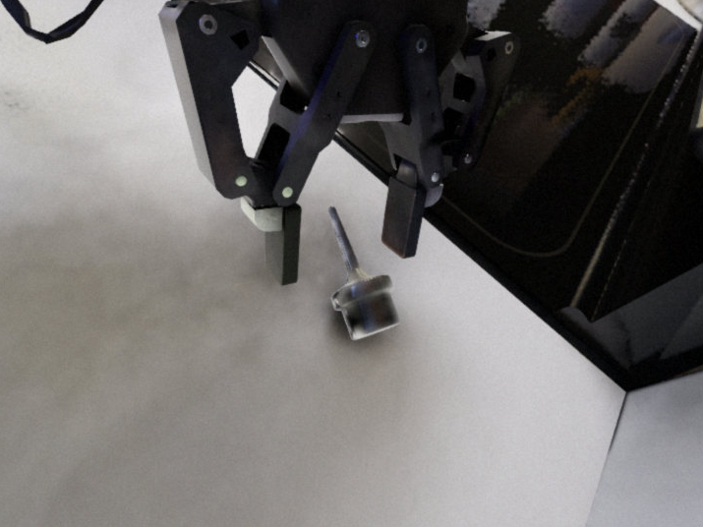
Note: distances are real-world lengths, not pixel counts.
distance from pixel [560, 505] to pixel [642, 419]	6.8 centimetres.
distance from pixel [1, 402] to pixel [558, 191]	36.9 centimetres.
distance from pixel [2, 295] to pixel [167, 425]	8.9 centimetres.
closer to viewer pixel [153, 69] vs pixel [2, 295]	Pixel [2, 295].
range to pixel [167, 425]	17.1 centimetres.
